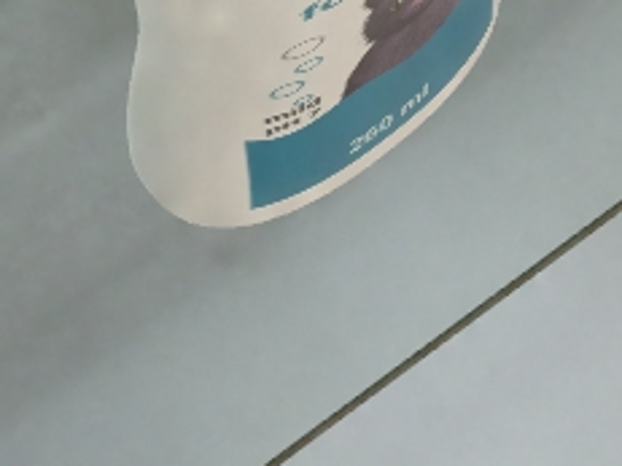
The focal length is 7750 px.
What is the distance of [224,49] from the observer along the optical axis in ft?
4.15

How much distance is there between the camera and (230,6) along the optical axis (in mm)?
1243

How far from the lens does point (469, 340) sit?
172.7cm

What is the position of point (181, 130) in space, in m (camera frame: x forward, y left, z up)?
(1.315, 0.022, 0.017)

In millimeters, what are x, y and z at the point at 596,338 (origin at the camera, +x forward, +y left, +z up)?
(1727, -64, -23)

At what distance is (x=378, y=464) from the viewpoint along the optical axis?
5.636ft

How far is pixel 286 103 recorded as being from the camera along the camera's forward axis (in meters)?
1.30

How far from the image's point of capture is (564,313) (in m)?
1.73

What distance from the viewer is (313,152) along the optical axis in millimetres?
1331

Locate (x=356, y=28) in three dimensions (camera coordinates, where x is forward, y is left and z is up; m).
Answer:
(1.283, -0.008, 0.034)

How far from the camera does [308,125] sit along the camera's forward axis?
1.32 metres

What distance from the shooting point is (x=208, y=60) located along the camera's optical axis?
1.27 metres
